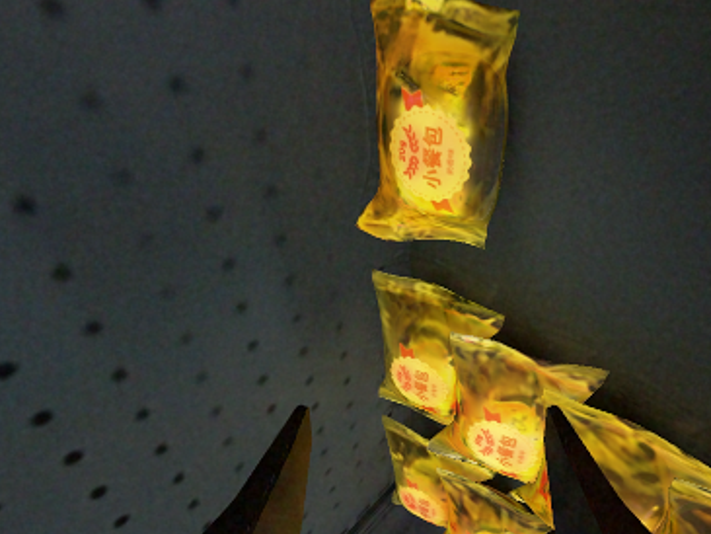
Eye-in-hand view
Depth comparison of the bun packet at (x=495, y=419) and the point at (x=215, y=527): the farther is the bun packet at (x=495, y=419).
The depth of the point at (x=567, y=460) is 3.6 inches.
Relative to the camera, the point at (x=569, y=513) sits at a depth of 3.7 inches.
The estimated depth of the point at (x=256, y=511) from the camera is 3.6 inches.
Relative to the camera, the point at (x=273, y=529) sits at a depth of 3.9 inches.
